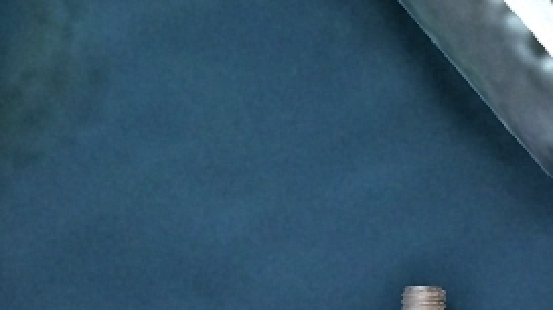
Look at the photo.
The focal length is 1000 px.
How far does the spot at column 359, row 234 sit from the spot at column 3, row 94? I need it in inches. 2.8 inches
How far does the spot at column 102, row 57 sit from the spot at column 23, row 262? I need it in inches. 1.6 inches
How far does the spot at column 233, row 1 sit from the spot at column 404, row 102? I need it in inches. 1.5 inches
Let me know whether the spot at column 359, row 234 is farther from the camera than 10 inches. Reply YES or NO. NO
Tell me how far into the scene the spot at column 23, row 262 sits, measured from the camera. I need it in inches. 7.5 inches
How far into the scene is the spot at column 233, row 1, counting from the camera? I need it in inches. 7.5 inches
